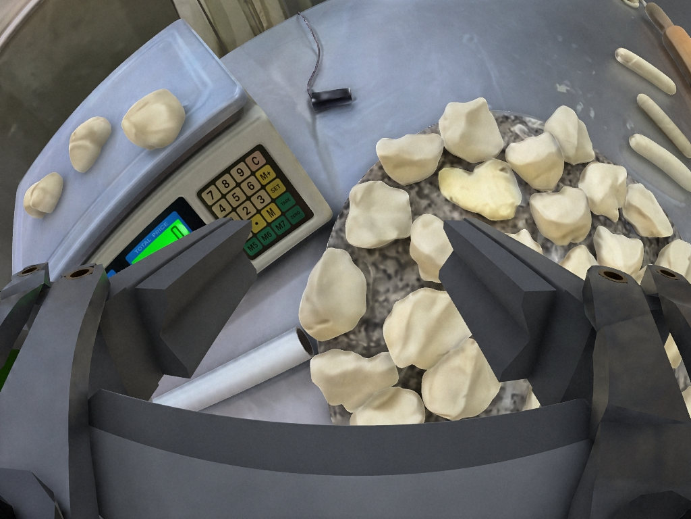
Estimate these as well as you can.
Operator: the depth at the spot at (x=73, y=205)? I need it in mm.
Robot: 209 millimeters.
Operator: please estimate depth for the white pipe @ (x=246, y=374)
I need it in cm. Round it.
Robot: 23 centimeters.
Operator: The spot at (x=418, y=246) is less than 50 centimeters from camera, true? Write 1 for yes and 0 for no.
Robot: 1
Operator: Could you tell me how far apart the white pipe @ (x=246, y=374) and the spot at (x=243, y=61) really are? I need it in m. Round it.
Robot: 0.40 meters.
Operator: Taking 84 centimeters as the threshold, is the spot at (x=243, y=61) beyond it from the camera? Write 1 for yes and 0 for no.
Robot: 0
